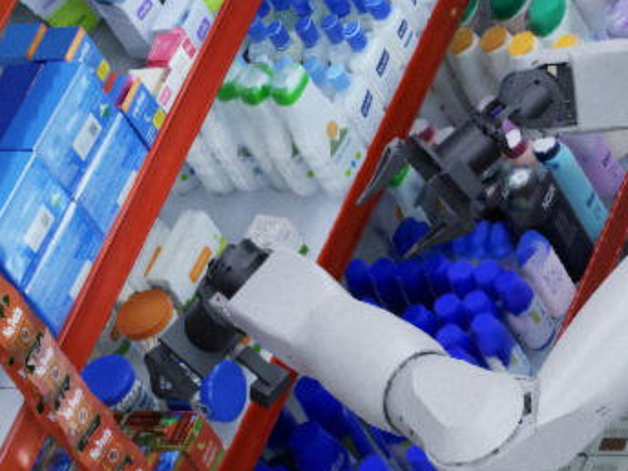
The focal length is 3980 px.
Question: Give me the range from the camera to the surface at (418, 303).
Answer: 4.74 m.

Question: How far off is the white bottle @ (362, 62) from whoever took this picture?
Answer: 4.61 m.

Question: What depth does the camera see the surface at (577, 188) at?
Answer: 4.79 m.

Question: is the camera less than 2 m away from the surface at (225, 351)
Answer: No.

Question: Is the gap between the camera and the surface at (491, 459) smaller than 8 m?
Answer: Yes.

Question: What's the straight distance from the white bottle @ (362, 62) over to the surface at (342, 429)?
Answer: 0.43 m.

Question: How far apart are the surface at (577, 188) and the surface at (373, 351) in real space, point to point?
Answer: 0.91 m.

Question: Which is nearer to the camera, would you say: the surface at (342, 429) or the surface at (373, 351)?
Answer: The surface at (373, 351).

